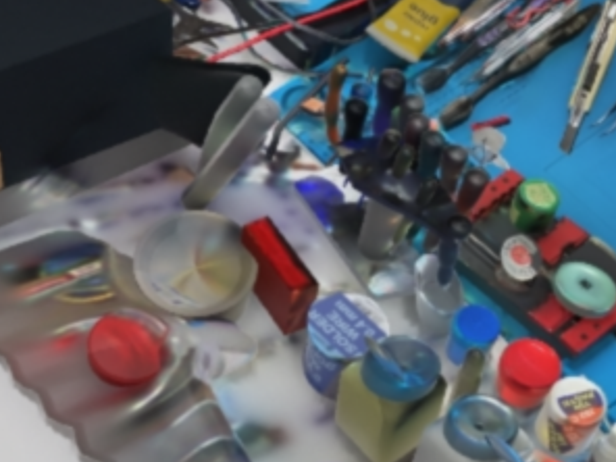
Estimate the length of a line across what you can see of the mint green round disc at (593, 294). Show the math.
Real span ≈ 4.4 cm
Endpoints: (553, 274), (615, 305)
Span in pixels = √((615 − 553)² + (305 − 274)²) = 69 px
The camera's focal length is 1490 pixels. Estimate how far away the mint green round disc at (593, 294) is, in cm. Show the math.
Depth = focal length × real span ÷ span in pixels = 1490 × 4.4 ÷ 69 = 95.0 cm
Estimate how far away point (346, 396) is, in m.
0.908
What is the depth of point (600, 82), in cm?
111.0
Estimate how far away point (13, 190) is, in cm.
100.1
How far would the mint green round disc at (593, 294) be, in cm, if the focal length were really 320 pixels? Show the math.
Depth = focal length × real span ÷ span in pixels = 320 × 4.4 ÷ 69 = 20.4 cm
